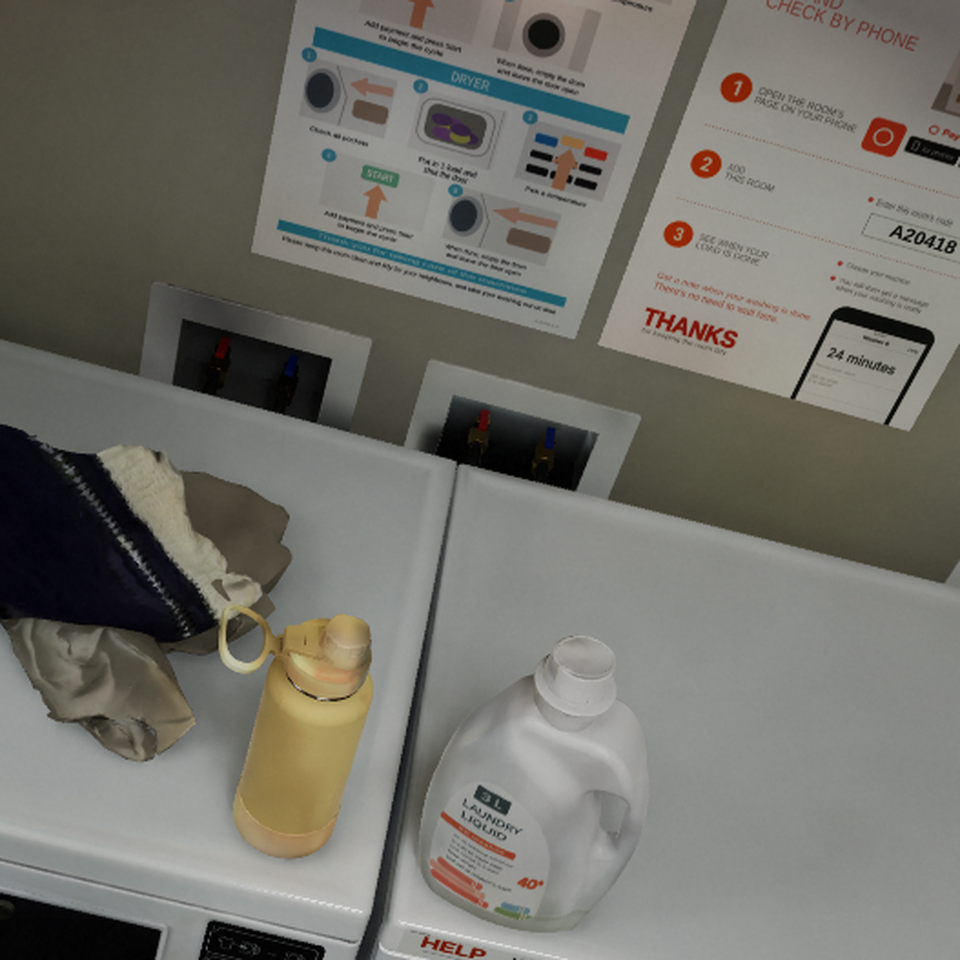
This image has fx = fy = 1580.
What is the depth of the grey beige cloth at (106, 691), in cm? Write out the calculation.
Actual size ≈ 11.4 cm
Opposite edges: (104, 746), (109, 626)
Size in pixels = √((109 - 104)² + (746 - 626)²) = 120 px
Distance from the camera = focal length · actual size / size in pixels = 1580 · 11.4 / 120 = 150.1 cm
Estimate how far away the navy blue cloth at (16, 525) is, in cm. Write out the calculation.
Actual size ≈ 17.9 cm
Opposite edges: (4, 619), (29, 435)
Size in pixels = √((29 - 4)² + (619 - 435)²) = 186 px
Distance from the camera = focal length · actual size / size in pixels = 1580 · 17.9 / 186 = 152.1 cm
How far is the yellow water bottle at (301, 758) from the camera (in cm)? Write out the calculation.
Actual size ≈ 8.8 cm
Opposite edges: (249, 745), (349, 771)
Size in pixels = √((349 - 249)² + (771 - 745)²) = 103 px
Distance from the camera = focal length · actual size / size in pixels = 1580 · 8.8 / 103 = 135.0 cm
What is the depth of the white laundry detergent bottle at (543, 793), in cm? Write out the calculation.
Actual size ≈ 18.2 cm
Opposite edges: (437, 767), (644, 819)
Size in pixels = √((644 - 437)² + (819 - 767)²) = 213 px
Distance from the camera = focal length · actual size / size in pixels = 1580 · 18.2 / 213 = 135.0 cm
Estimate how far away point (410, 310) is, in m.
1.91
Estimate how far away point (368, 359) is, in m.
1.97
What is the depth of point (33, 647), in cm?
149.5
